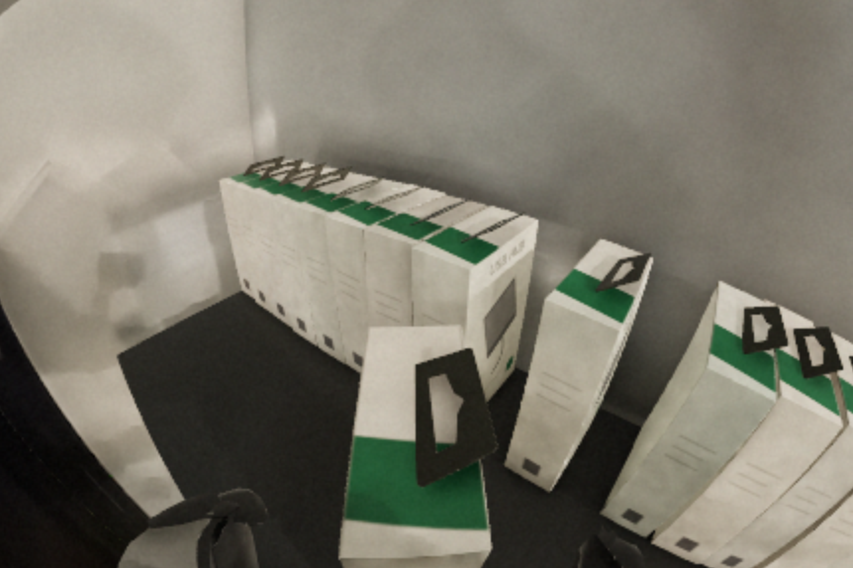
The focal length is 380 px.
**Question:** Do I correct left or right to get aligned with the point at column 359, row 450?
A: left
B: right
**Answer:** A

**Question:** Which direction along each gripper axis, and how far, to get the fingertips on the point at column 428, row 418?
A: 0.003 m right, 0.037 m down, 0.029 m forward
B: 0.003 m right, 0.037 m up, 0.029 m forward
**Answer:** B

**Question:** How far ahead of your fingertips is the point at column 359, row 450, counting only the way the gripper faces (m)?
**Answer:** 0.020 m

